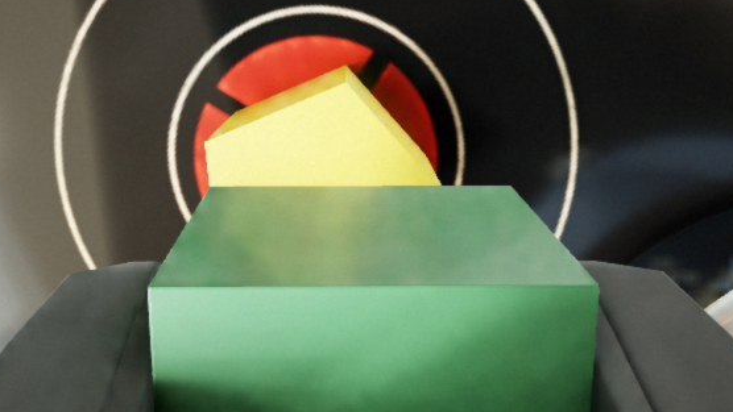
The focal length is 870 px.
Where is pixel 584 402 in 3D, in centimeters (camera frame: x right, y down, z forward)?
(1.9, 1.7, 7.5)

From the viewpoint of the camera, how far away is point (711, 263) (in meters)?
0.153

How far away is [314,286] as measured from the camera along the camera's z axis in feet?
0.235

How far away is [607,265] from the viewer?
0.302 feet

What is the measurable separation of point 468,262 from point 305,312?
0.016 meters

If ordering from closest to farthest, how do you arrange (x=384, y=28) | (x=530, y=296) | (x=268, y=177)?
(x=530, y=296) < (x=268, y=177) < (x=384, y=28)

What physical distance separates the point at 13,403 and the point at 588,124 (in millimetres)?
137

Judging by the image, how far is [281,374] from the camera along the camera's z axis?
7.3 cm

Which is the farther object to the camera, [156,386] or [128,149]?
[128,149]

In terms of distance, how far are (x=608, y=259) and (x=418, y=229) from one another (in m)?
0.109

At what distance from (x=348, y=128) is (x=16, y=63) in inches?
3.09

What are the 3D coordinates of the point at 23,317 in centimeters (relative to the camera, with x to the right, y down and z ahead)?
(-7.4, 2.4, 18.6)

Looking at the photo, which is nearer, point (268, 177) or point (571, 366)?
point (571, 366)

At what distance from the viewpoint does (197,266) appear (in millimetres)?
76

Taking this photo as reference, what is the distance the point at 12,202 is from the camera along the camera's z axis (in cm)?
18.0

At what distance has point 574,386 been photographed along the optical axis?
0.075 meters

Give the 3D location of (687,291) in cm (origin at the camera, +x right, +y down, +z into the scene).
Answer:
(5.5, 1.5, 15.0)

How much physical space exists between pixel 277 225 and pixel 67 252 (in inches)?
4.28

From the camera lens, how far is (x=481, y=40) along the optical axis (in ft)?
0.574

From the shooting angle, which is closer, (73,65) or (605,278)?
(605,278)

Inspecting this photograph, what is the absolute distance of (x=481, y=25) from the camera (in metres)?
0.174

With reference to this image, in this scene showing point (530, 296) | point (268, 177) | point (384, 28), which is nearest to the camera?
point (530, 296)

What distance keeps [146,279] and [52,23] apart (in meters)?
0.105
